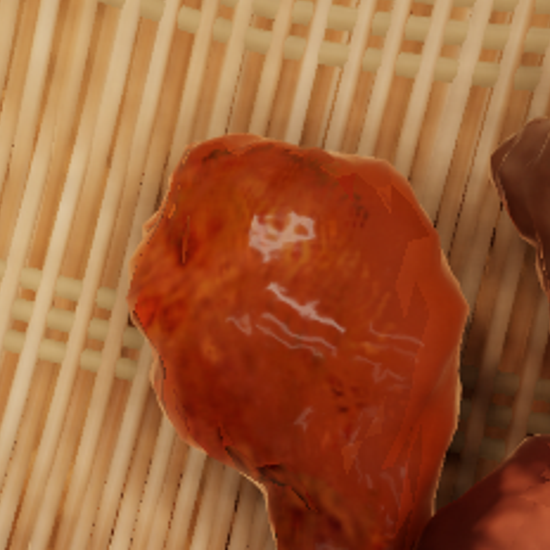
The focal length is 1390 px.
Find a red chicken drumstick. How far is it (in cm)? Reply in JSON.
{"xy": [349, 411], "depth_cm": 12.6}
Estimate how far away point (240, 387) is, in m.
0.128
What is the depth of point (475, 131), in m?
0.148
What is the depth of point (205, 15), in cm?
14.9
